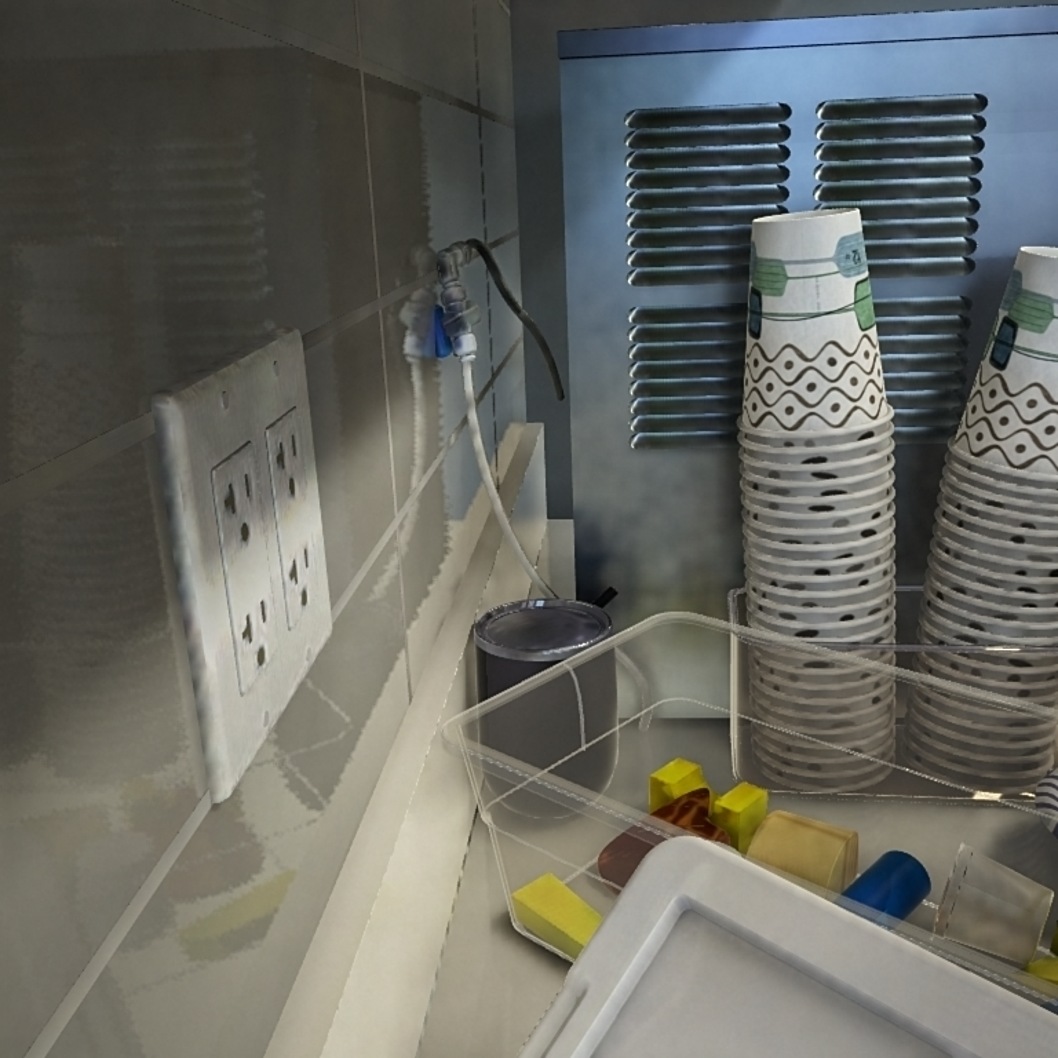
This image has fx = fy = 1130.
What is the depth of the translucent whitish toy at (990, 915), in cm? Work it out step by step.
Real size ≈ 3.9 cm
Opposite edges: (980, 948), (1007, 868)
Apparent size = √((1007 − 980)² + (948 − 868)²) = 84 px
Distance from the camera = focal length × real size / apparent size = 1130 × 3.9 / 84 = 52.5 cm
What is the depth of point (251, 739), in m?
0.329
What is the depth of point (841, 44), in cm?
65.0
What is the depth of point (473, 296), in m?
0.831
